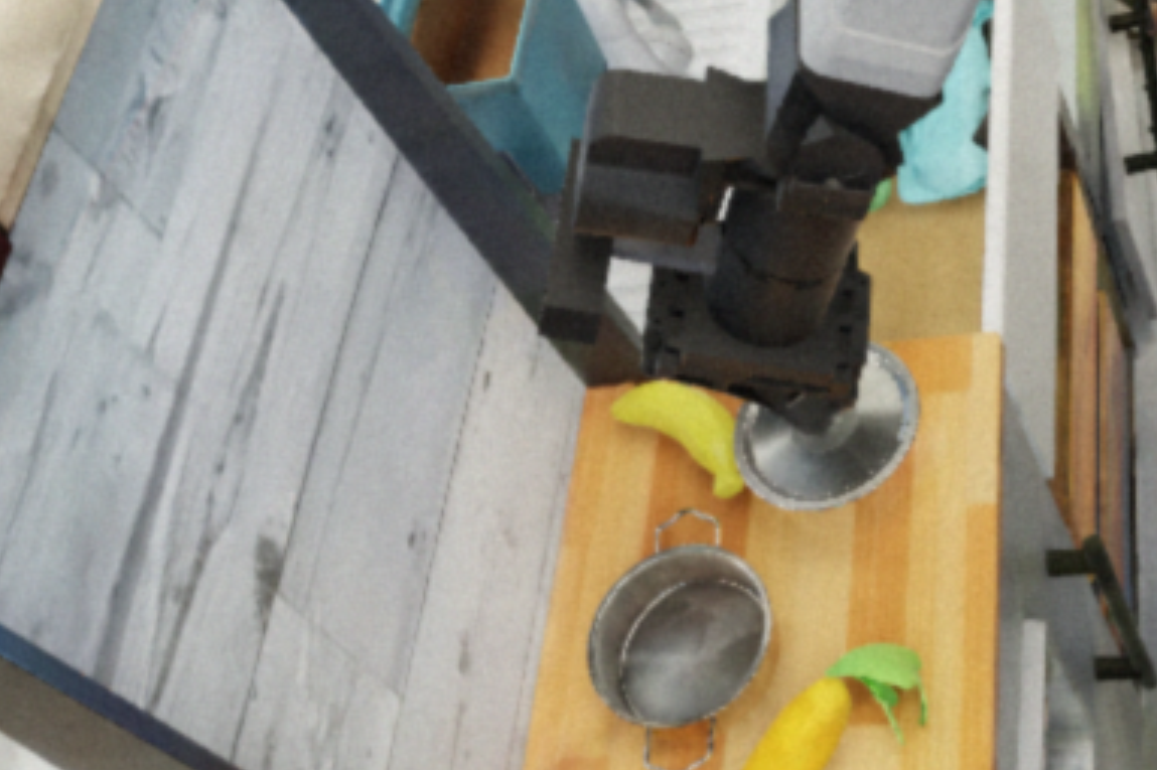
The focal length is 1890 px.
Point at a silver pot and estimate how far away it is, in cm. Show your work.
Position in the image: (693, 650)
Opposite edges: (619, 716), (752, 566)
Apparent size = sqrt((752 - 619)^2 + (716 - 566)^2) = 200 px
True size ≈ 9.8 cm
Distance = focal length * true size / apparent size = 1890 * 9.8 / 200 = 92.6 cm
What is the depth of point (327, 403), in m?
0.846
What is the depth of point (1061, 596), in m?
1.169
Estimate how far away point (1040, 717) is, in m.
1.023
